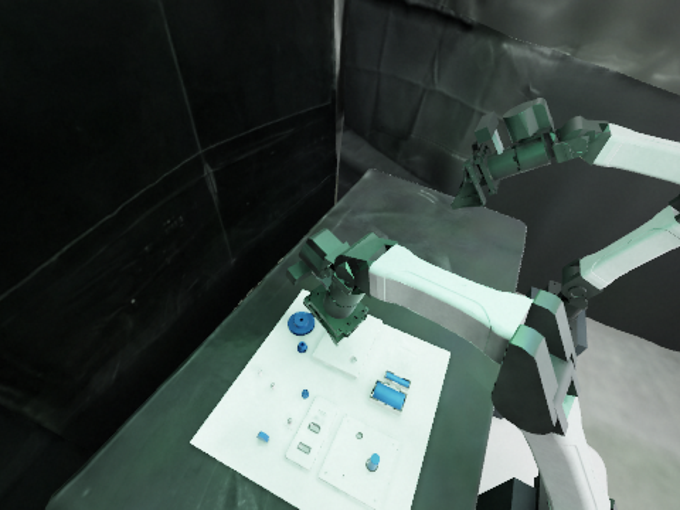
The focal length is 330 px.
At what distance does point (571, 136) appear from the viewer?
543mm

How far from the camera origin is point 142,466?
56.4 centimetres

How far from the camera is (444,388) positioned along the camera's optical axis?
67.4cm

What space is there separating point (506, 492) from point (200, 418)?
1.889 ft

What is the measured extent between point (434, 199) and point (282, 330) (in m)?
0.724

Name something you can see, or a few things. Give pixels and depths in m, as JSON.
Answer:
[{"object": "white task board", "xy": [330, 437], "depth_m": 0.598}, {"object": "thick blue cylinder", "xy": [380, 393], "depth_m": 0.626}]

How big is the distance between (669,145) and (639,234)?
0.181 m

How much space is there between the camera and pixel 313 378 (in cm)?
67.2

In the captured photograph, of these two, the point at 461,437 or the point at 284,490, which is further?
the point at 461,437

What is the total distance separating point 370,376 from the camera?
0.681m

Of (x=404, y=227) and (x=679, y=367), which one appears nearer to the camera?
(x=404, y=227)

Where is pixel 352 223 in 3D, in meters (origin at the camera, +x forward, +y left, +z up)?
(1.035, -0.043, 0.100)

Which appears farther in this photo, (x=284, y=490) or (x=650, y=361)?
(x=650, y=361)

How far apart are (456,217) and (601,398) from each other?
1.165 meters

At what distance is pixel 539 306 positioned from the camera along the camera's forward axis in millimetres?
327

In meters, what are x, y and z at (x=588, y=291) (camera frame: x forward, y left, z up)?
(0.705, -0.563, -0.082)

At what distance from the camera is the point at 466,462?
1.911 feet

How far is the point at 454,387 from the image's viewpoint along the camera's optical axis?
67.7 cm
